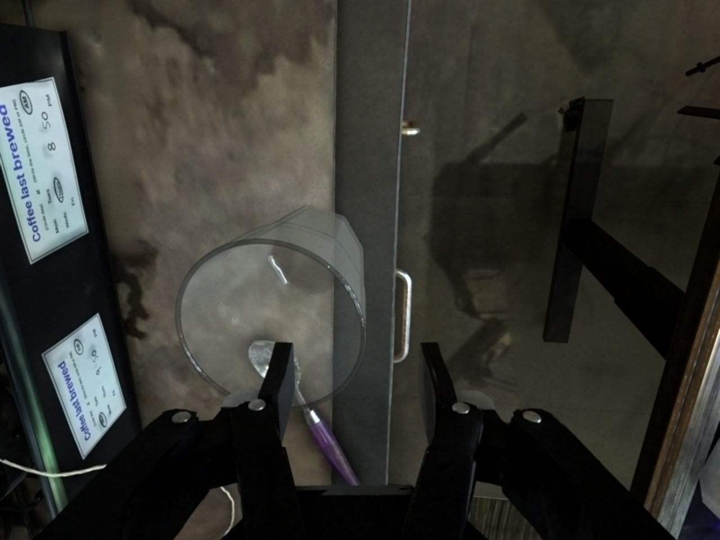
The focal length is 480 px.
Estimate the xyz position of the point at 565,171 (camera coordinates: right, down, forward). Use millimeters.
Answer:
(481, -230, 1124)

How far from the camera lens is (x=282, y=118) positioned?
0.31 metres

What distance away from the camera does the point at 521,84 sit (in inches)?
41.95

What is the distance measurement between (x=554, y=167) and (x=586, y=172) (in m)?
0.09

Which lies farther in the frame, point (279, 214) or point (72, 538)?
point (279, 214)

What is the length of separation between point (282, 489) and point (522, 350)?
1.30m

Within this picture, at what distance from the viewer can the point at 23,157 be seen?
267 millimetres

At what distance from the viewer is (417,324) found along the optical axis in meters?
1.31

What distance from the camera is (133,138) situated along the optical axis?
1.056 feet

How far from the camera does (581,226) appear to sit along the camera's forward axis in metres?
1.02

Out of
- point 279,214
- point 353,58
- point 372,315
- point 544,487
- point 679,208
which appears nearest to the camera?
point 544,487

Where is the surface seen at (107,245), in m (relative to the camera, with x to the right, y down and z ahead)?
(-0.184, -0.018, 0.349)

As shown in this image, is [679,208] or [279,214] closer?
[279,214]

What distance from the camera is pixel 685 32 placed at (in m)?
1.00

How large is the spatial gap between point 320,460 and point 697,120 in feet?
3.69

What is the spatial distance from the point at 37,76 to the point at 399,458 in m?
1.44

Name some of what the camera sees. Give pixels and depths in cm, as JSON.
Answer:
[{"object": "purple handled utensil", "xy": [342, 471], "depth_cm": 39.3}, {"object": "clear plastic cup", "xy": [315, 279], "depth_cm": 34.0}]

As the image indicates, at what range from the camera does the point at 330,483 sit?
0.42 metres
